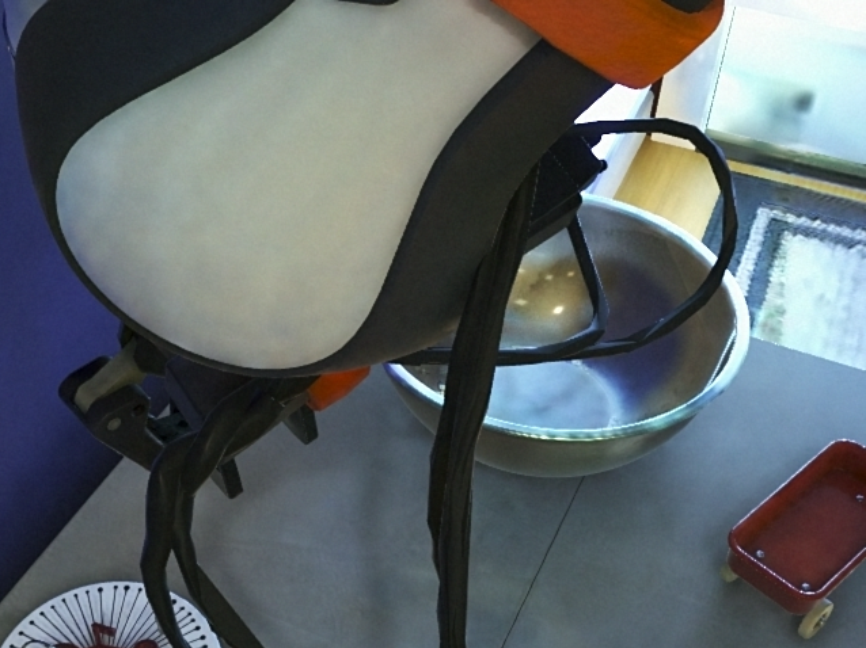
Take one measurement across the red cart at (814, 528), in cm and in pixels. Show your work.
Physical span ≈ 5.0 cm
Opposite edges: (769, 495), (861, 562)
Span in the image = √((861 - 769)² + (562 - 495)²) = 114 px
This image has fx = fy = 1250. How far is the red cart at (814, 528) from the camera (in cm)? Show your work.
Distance from the camera = focal length · physical span / span in the image = 1250 · 5.0 / 114 = 54.8 cm
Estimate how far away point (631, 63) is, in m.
0.178
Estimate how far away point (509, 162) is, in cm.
20.0
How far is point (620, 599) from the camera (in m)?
0.596
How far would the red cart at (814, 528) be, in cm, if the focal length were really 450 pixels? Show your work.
Distance from the camera = focal length · physical span / span in the image = 450 · 5.0 / 114 = 19.7 cm
